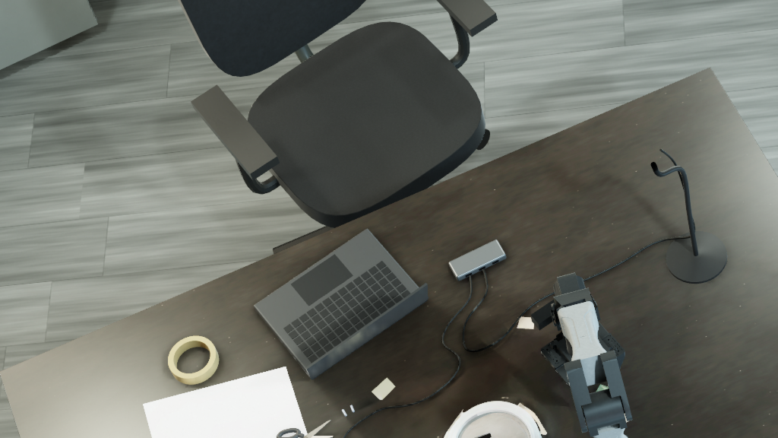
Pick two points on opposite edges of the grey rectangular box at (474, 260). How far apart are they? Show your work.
Physical size ≈ 11.0 cm
Edges: (452, 272), (502, 248)
Size in pixels = √((502 − 452)² + (272 − 248)²) = 55 px
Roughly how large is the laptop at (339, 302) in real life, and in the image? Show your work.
Physical size ≈ 28.6 cm
Edges: (281, 343), (398, 263)
Size in pixels = √((398 − 281)² + (343 − 263)²) = 142 px
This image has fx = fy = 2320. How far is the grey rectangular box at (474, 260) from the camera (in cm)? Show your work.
Depth = focal length × physical size ÷ size in pixels = 2320 × 11.0 ÷ 55 = 464.0 cm
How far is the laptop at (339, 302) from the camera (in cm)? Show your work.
Depth = focal length × physical size ÷ size in pixels = 2320 × 28.6 ÷ 142 = 467.3 cm
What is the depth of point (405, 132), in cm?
523.5
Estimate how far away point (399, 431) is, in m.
4.496
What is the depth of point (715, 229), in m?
4.613
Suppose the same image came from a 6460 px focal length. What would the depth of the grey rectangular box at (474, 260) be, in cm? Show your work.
Depth = focal length × physical size ÷ size in pixels = 6460 × 11.0 ÷ 55 = 1292.0 cm
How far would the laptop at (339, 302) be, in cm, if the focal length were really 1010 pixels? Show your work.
Depth = focal length × physical size ÷ size in pixels = 1010 × 28.6 ÷ 142 = 203.4 cm
